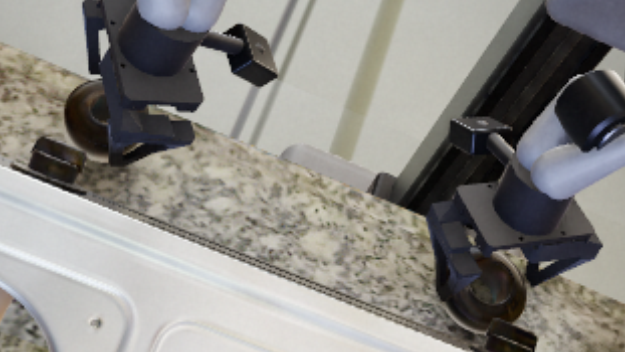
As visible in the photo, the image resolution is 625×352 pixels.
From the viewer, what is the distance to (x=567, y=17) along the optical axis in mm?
879

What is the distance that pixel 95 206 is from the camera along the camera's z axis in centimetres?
64.3

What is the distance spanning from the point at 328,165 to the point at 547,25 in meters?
0.665

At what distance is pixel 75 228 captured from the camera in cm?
63.4

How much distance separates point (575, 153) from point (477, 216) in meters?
0.095

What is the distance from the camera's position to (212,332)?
62.6 cm

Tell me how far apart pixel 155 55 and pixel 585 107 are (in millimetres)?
319

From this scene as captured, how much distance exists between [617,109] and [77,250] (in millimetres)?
385

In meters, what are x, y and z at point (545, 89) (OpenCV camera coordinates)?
(0.290, -0.107, 1.150)

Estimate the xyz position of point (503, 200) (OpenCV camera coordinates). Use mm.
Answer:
(150, 19, 730)

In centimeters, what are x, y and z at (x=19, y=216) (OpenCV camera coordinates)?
(-19.1, 2.6, 62.9)

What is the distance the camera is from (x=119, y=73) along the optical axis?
27.70 inches

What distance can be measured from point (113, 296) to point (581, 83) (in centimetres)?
36.4

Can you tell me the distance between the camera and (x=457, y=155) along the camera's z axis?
1.280 m

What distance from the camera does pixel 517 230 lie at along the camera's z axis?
2.397 feet

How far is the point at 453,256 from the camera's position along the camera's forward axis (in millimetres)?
739

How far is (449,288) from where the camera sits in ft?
2.540
